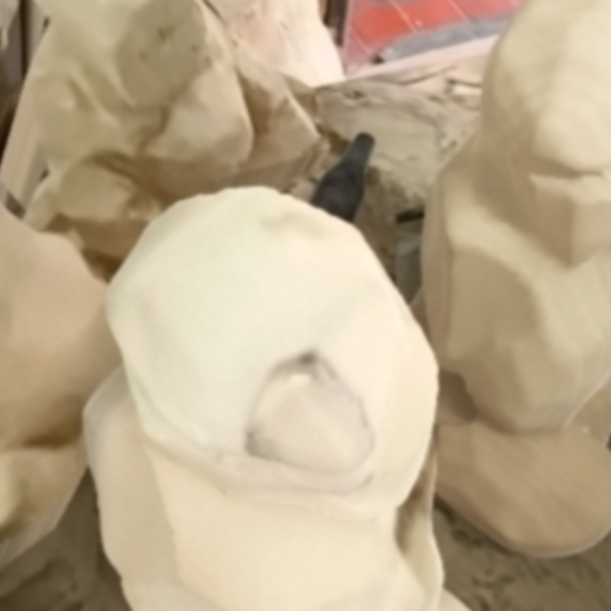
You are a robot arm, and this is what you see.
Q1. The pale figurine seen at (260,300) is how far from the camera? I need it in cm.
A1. 13.3

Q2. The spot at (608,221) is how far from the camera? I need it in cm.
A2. 19.2

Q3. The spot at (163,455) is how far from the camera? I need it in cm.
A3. 16.9

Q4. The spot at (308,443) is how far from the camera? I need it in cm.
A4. 13.7

